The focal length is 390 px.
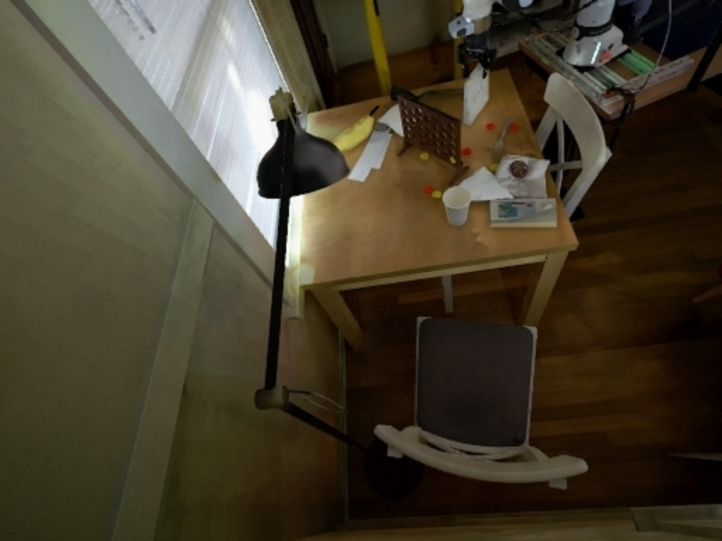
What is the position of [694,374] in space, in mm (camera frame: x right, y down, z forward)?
(1355, 421, 1576)

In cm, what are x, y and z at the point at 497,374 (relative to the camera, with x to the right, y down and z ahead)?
(44.7, 34.0, 127.4)

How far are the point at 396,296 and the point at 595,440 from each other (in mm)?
1047

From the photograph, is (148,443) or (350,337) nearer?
(148,443)

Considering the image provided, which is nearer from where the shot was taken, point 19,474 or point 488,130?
point 19,474

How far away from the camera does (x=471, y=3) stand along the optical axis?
3.858ft

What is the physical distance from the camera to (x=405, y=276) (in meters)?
1.329

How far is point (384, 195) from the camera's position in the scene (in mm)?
1433

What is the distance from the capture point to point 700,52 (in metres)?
1.451

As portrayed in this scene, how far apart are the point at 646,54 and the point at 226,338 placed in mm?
1849

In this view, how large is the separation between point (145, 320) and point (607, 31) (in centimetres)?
175.0

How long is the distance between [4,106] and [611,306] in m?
2.087

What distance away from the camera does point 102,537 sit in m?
0.525

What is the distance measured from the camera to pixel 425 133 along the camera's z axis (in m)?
1.356

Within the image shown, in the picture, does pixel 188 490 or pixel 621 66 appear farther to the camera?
pixel 621 66

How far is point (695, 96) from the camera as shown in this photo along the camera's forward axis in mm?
2266

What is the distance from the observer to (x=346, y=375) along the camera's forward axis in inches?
74.65
